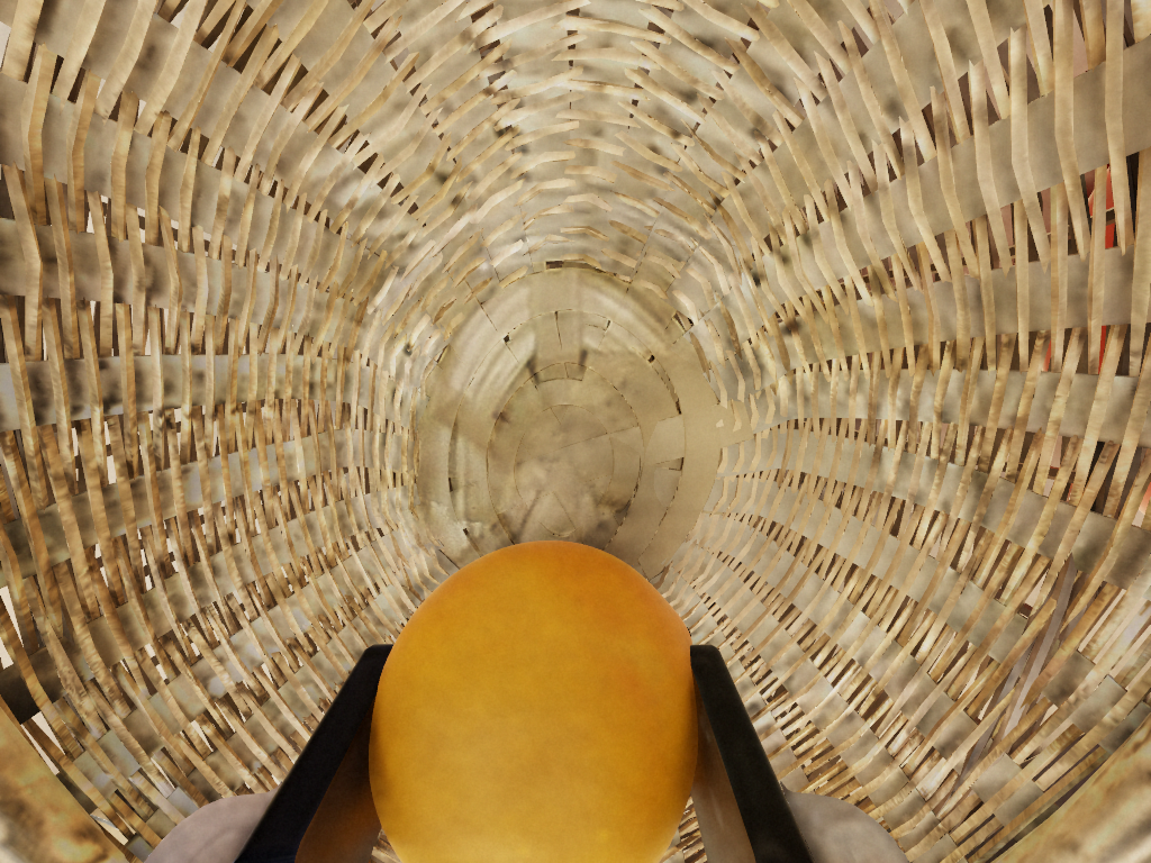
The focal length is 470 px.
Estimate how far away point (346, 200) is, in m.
0.075
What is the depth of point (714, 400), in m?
0.094
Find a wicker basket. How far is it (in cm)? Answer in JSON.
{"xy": [1050, 636], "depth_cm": 7.0}
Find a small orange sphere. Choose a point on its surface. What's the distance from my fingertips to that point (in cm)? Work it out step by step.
Where the fingertips would meet: at (546, 670), depth ≈ 9.3 cm
Small orange sphere: at (571, 734), depth ≈ 6.2 cm
Forward = object depth - fingertip depth = 6.2 - 9.3 = -3.1 cm
Right of the fingertips ≈ 0.5 cm
Down from the fingertips ≈ -0.8 cm
Total distance = √(forward² + right² + down²) = √((-3.1)² + 0.5² + (-0.8)²) = 3.2 cm
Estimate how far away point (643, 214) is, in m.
0.081
